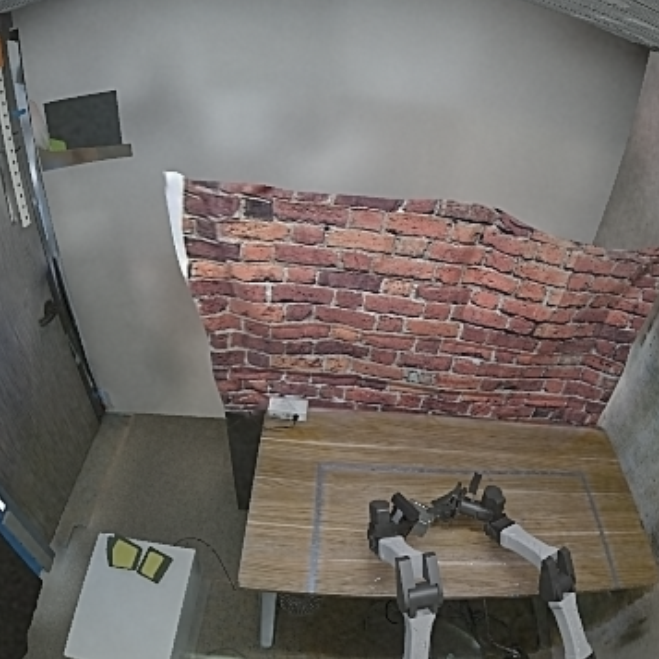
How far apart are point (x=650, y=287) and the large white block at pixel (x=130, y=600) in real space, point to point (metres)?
2.40 meters.

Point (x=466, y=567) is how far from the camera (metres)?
1.24 meters.

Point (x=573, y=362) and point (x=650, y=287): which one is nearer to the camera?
Point (x=650, y=287).

